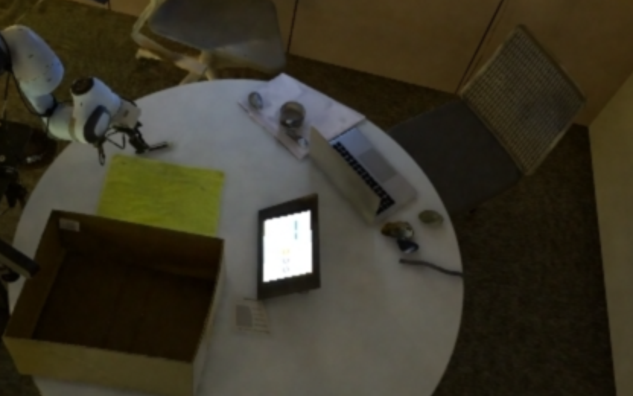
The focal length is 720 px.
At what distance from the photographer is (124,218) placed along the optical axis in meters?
2.206

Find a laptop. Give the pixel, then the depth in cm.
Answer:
(355, 178), 221.1 cm

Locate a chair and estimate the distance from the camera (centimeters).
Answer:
[477,157], 286.9 centimeters

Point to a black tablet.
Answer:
[279,245]

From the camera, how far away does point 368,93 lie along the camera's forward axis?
11.635ft

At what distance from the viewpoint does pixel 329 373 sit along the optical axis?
6.777 feet

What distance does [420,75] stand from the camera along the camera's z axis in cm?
355.7

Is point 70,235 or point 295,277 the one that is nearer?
point 70,235

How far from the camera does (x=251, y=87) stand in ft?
8.342

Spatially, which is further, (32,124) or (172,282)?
(32,124)

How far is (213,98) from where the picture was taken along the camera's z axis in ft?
8.183

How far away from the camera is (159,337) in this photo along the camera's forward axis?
203.7 centimetres

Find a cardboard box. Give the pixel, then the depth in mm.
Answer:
(101, 267), 2115 mm

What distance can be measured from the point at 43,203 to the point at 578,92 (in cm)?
185.4

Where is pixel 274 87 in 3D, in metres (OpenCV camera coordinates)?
(-0.149, -0.393, 2.547)

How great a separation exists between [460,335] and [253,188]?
1.188 meters

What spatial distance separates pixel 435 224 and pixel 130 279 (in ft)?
3.214

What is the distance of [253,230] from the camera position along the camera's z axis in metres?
2.259

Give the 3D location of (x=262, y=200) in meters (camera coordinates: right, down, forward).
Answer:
(-0.174, 0.007, 2.319)

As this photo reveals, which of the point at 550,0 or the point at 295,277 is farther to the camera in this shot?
the point at 550,0

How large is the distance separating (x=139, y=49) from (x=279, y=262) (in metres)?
1.669
